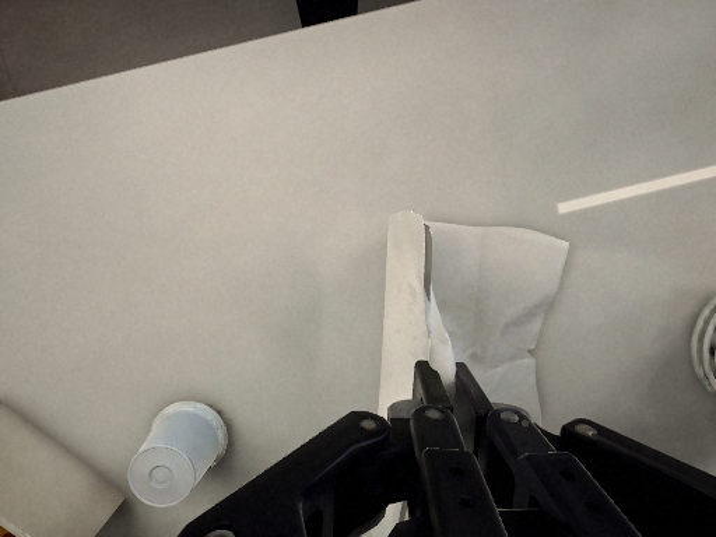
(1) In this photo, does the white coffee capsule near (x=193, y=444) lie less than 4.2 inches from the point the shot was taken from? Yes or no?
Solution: No
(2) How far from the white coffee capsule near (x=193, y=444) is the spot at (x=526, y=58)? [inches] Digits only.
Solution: 12.1
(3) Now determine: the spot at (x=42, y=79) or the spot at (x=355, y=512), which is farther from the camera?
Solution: spot at (x=42, y=79)
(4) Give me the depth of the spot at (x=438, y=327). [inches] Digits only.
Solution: 6.4
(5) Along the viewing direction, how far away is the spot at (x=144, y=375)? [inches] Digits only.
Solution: 11.4
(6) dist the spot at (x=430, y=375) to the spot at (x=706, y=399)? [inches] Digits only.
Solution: 10.6
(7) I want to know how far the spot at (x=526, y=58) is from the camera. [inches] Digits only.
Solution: 10.8
